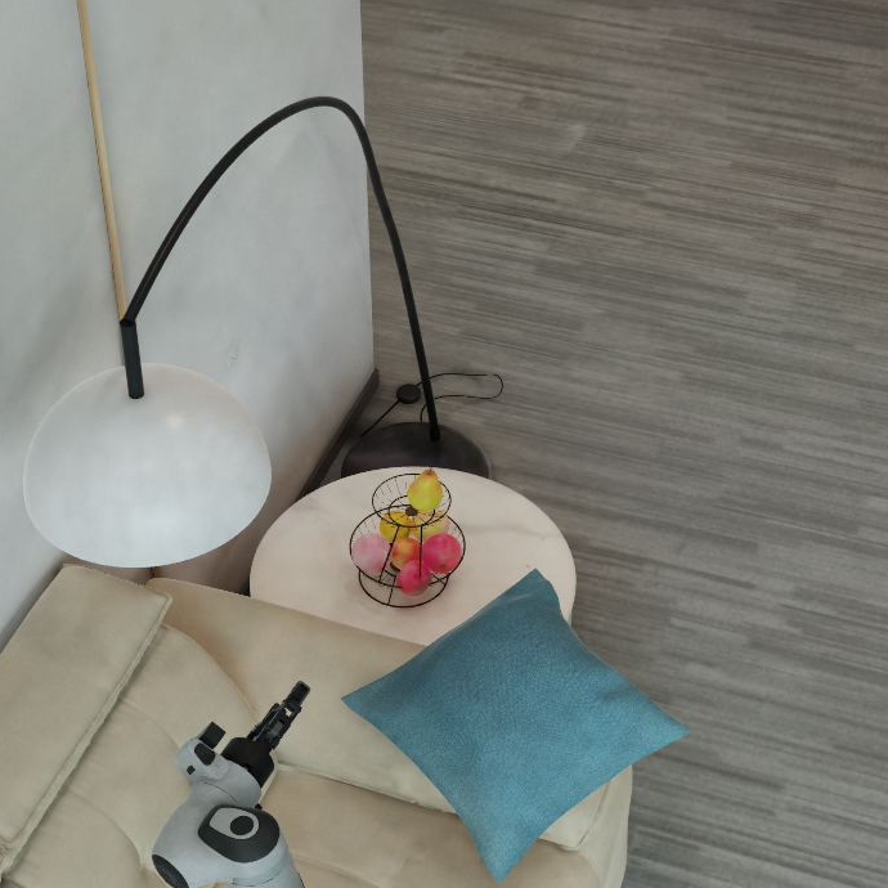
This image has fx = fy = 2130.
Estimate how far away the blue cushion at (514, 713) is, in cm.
367.5
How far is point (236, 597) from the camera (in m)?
4.06
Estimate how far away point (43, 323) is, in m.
3.54
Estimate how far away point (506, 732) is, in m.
3.62
